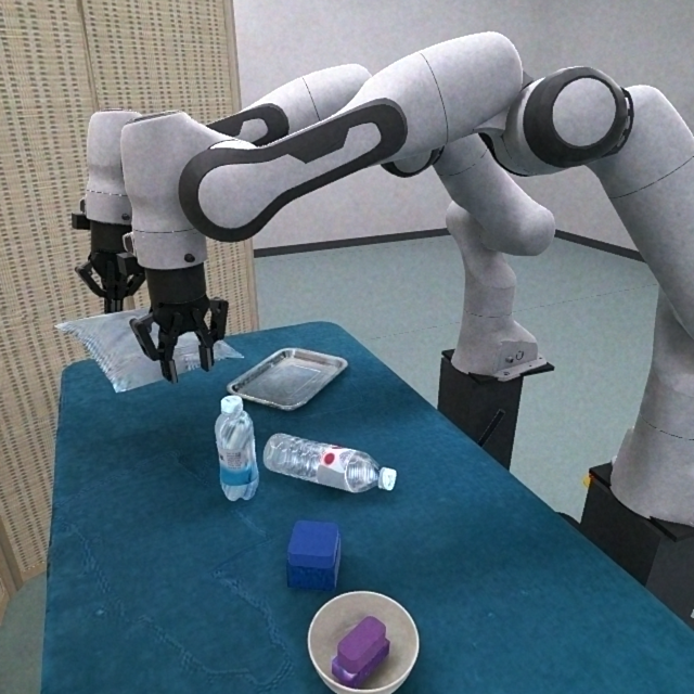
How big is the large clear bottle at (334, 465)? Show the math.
Real size ≈ 19.3 cm
Opposite edges: (264, 448), (378, 477)
Apparent size = √((378 - 264)² + (477 - 448)²) = 118 px
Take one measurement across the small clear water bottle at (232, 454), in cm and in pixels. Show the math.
Real size ≈ 5.3 cm
Opposite edges: (219, 456), (254, 452)
Apparent size = √((254 - 219)² + (456 - 452)²) = 35 px
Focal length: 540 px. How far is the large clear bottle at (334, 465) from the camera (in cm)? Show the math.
Distance from the camera = focal length · real size / apparent size = 540 · 19.3 / 118 = 88.3 cm
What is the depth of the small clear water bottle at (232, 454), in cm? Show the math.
Distance from the camera = focal length · real size / apparent size = 540 · 5.3 / 35 = 81.8 cm
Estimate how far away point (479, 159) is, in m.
0.98
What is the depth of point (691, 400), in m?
0.73
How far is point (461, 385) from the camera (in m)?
1.25
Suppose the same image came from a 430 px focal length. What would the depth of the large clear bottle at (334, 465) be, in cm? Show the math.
Distance from the camera = focal length · real size / apparent size = 430 · 19.3 / 118 = 70.3 cm
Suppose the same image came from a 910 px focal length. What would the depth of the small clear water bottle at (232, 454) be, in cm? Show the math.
Distance from the camera = focal length · real size / apparent size = 910 · 5.3 / 35 = 137.8 cm
